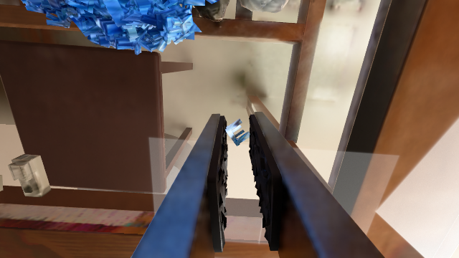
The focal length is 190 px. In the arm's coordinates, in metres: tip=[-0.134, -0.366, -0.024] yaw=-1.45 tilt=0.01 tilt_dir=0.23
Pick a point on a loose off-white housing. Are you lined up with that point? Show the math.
Loose off-white housing: pixel (29, 166)
Going straight down, the gripper lands at: (236, 121)
Error right in the picture: about -0.131 m
Error up in the picture: about -0.020 m
Picture right, in the arm's axes = (cos(yaw), sin(yaw)) = (cos(-1.45), sin(-1.45)) = (0.121, -0.993)
Picture up, in the arm's axes = (-sin(yaw), cos(yaw)) = (0.993, 0.121)
Move = error right * picture right + error up * picture up = -0.131 * (0.121, -0.993) + (-0.020) * (0.993, 0.121) = (-0.036, 0.128) m
Target = tip + move = (-0.134, -0.366) + (-0.036, 0.128) = (-0.170, -0.238) m
Length of the move = sqrt((-0.036)^2 + 0.128^2) = 0.133 m
Lined up (within 0.02 m)? 0.133 >= 0.02, so no
